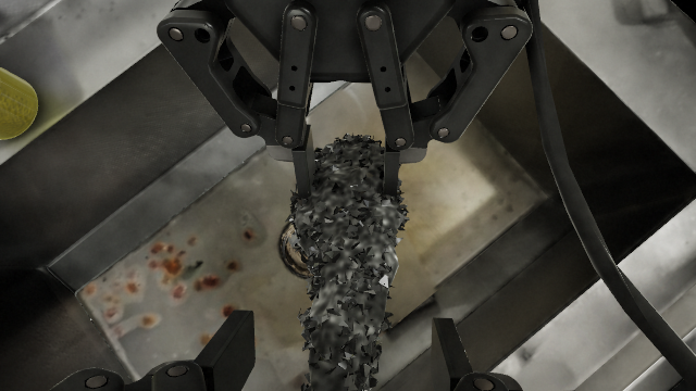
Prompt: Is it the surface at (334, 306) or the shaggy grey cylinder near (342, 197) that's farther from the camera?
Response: I think the shaggy grey cylinder near (342, 197).

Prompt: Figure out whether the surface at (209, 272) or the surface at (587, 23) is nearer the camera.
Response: The surface at (587, 23) is closer to the camera.

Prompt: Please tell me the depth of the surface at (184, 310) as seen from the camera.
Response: Its depth is about 58.7 centimeters.

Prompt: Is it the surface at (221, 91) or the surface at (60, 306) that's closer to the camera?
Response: The surface at (221, 91) is nearer the lens.

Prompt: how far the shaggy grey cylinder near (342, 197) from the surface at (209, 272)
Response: 43.7 centimeters or so.

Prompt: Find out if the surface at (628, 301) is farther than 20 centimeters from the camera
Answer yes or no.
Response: no

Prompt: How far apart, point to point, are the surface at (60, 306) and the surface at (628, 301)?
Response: Close to 63.8 centimeters.

